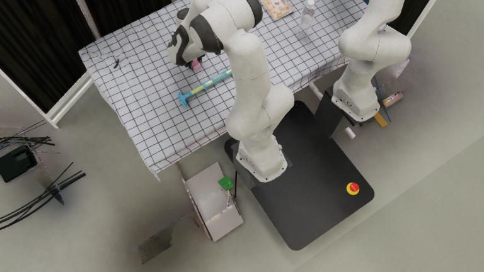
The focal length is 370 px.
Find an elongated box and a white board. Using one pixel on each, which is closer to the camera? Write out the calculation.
Elongated box: at (390, 99), depth: about 236.7 cm
White board: at (217, 198), depth: about 211.4 cm
Compare the depths: 211.4 < 236.7
Closer to the camera: white board
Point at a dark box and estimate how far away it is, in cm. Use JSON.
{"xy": [12, 159], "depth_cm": 218.0}
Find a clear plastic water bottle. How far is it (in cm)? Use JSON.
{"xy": [305, 29], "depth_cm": 171.0}
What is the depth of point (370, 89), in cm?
155.0
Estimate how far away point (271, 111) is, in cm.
119.4
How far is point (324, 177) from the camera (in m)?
2.039
